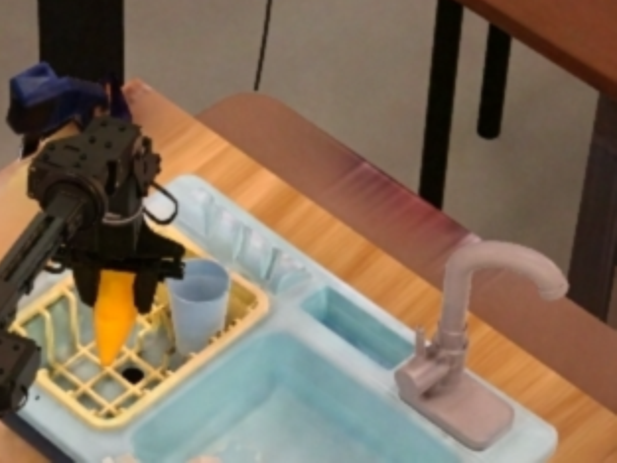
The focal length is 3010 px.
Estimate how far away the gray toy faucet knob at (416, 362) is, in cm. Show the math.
True span ≈ 3.9 cm
Edges: (394, 380), (436, 347)
Span in the image = sqrt((436 - 394)^2 + (380 - 347)^2) = 53 px
Distance = focal length * true span / span in the image = 3010 * 3.9 / 53 = 221.5 cm
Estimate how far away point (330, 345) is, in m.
2.297
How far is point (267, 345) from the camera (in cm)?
231.9
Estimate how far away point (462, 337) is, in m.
2.217
